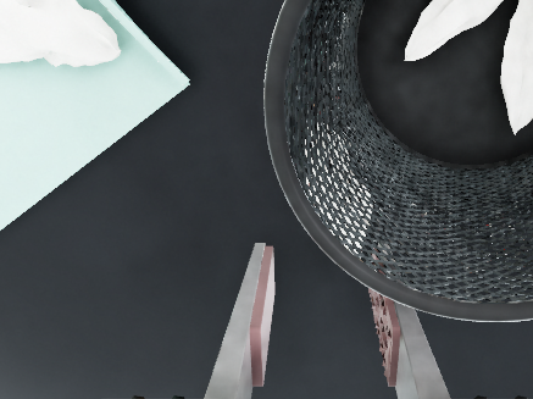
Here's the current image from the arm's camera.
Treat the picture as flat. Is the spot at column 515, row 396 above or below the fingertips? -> below
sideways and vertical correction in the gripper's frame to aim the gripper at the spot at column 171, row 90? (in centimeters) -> left 5.7 cm and up 5.7 cm
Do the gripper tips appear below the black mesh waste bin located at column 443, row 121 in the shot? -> yes
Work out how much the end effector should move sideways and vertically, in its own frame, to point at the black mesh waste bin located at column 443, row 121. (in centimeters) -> right 4.3 cm and up 5.0 cm
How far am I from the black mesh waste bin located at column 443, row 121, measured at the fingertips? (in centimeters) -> 6.8 cm
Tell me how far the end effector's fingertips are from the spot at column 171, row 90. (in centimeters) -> 9.0 cm
